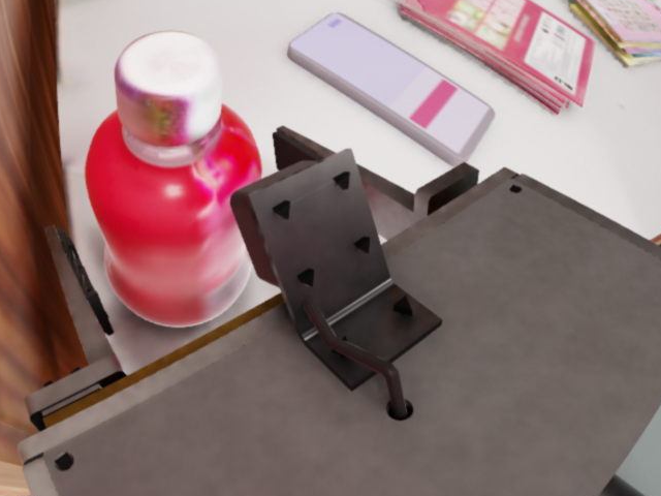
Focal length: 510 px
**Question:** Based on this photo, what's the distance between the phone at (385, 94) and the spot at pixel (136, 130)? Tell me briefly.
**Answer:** About 234 mm apart.

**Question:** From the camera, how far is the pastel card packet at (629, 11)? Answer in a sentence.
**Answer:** I'd estimate 516 mm.

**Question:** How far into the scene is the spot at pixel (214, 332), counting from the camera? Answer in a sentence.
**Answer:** I'd say 124 mm.

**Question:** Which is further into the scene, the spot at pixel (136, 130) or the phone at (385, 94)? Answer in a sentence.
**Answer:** That would be the phone at (385, 94).

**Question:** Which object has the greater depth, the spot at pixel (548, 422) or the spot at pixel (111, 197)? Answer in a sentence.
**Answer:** That would be the spot at pixel (111, 197).

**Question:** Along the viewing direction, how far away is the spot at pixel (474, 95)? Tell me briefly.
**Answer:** Close to 373 mm.

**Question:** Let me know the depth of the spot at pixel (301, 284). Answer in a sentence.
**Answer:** The camera is 111 mm from the spot at pixel (301, 284).

